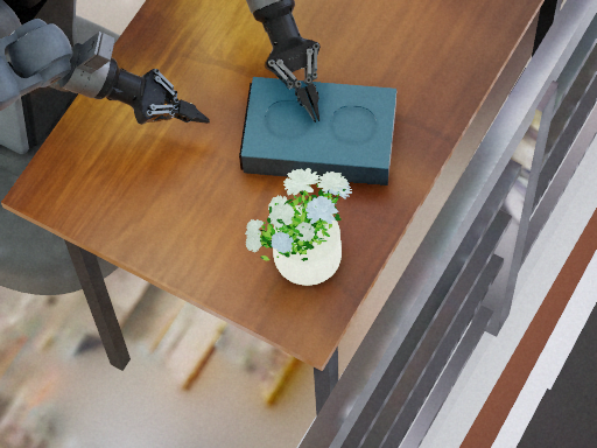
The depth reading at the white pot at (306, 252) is 2.45 m.
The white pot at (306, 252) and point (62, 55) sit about 0.48 m from each other.
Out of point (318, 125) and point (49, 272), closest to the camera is point (318, 125).
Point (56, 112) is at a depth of 3.14 m.
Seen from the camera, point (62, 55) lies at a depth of 2.49 m.
